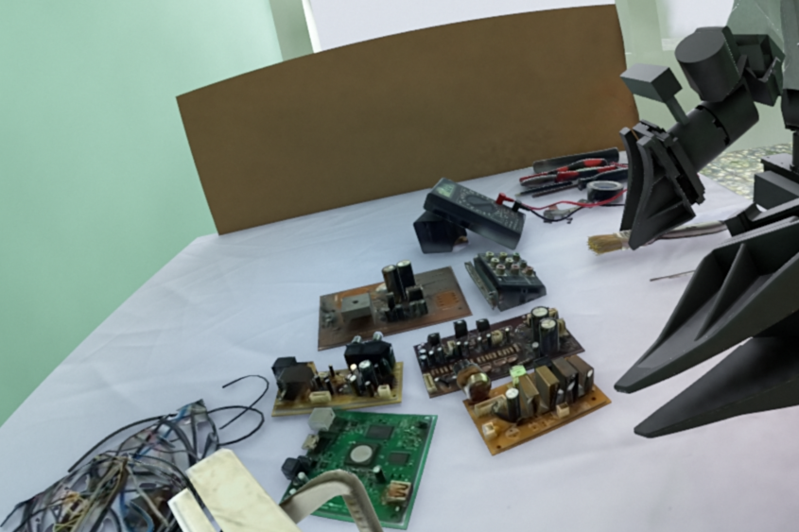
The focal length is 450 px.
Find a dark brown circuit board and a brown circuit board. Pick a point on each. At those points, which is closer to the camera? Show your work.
Dark brown circuit board: pixel (452, 364), depth ≈ 37.0 cm
Brown circuit board: pixel (395, 316), depth ≈ 46.0 cm
Comparison: 37.0 < 46.0
Closer to the camera: dark brown circuit board
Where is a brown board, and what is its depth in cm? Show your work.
Pixel: (414, 136)
Opposite edges: (392, 34), (424, 188)
Span in the image = √((424 − 392)² + (188 − 34)²) = 157 px
Real span ≈ 29.8 cm
Distance = focal length × real span ÷ span in the image = 450 × 29.8 ÷ 157 = 85.4 cm
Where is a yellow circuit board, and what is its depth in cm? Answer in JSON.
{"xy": [303, 388], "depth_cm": 35.5}
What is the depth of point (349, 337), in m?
0.440
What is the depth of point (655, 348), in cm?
16.2
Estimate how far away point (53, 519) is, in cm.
22.8
